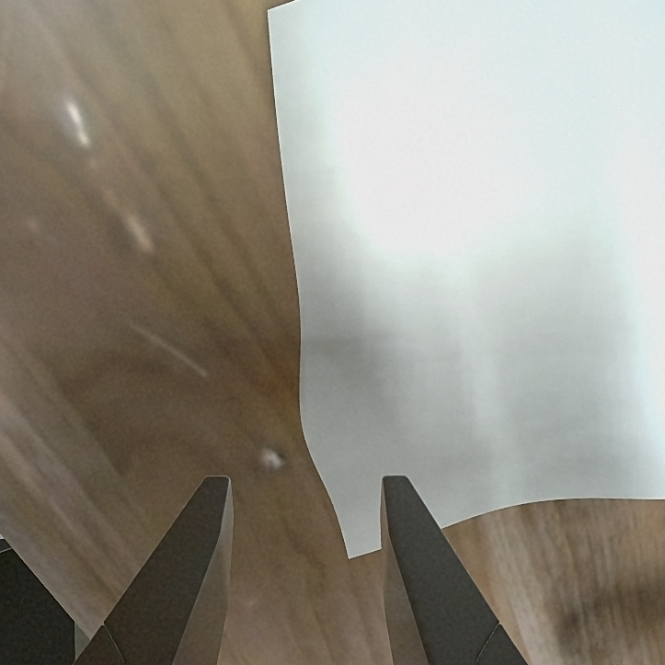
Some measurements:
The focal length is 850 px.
Does pixel (588,235) appear on the left or right relative to the tool tip?
Right
In the left-right direction, how far is pixel (399,395) from the fingers? Roughly is fine.
Right: 2 cm
So how far away from us is pixel (588,235) in this picture? Roughly is fine.
~20 cm
Would a 8.2 cm advance of the TCP along its approach vector fall short of pixel (399,395)? Answer yes or no.
No
